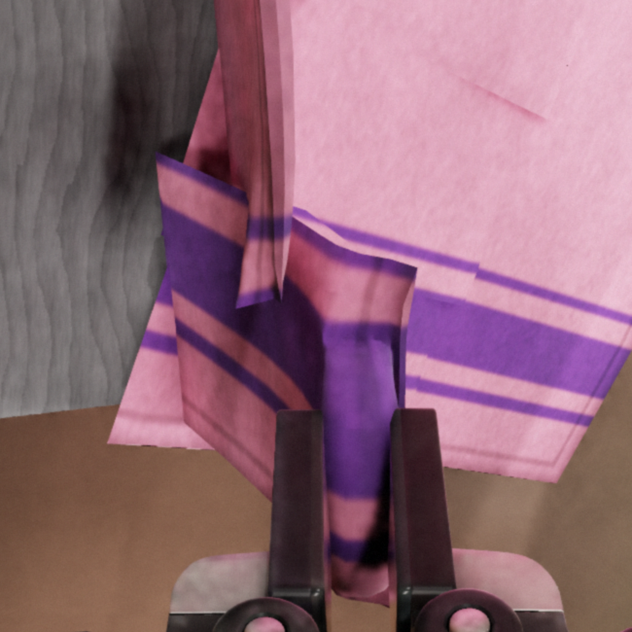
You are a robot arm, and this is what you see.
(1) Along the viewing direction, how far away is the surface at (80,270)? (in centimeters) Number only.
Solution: 22.8
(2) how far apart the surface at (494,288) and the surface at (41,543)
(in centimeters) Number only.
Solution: 19.2
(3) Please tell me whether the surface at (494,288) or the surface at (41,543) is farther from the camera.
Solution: surface at (41,543)
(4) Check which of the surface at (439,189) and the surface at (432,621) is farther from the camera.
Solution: surface at (439,189)
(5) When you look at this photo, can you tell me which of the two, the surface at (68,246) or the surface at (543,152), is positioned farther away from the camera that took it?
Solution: surface at (543,152)
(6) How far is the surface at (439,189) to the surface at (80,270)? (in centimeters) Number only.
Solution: 9.5
